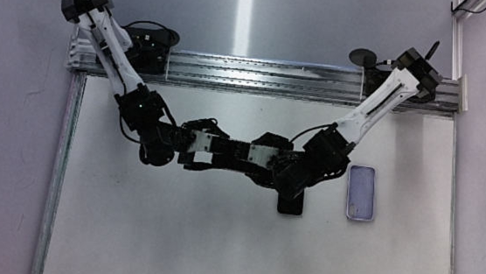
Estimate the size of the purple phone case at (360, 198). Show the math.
Physical size ≈ 15.2 cm
Edges: (359, 219), (362, 165)
Size in the image = √((362 − 359)² + (219 − 165)²) = 54 px
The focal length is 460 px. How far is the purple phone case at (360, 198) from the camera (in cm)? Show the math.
Distance = focal length × physical size ÷ size in the image = 460 × 15.2 ÷ 54 = 129.5 cm
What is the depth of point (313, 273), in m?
1.25
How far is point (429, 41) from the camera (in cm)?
139.3
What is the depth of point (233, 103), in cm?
135.7
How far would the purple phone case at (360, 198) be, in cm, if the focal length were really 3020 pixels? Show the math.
Distance = focal length × physical size ÷ size in the image = 3020 × 15.2 ÷ 54 = 850.1 cm
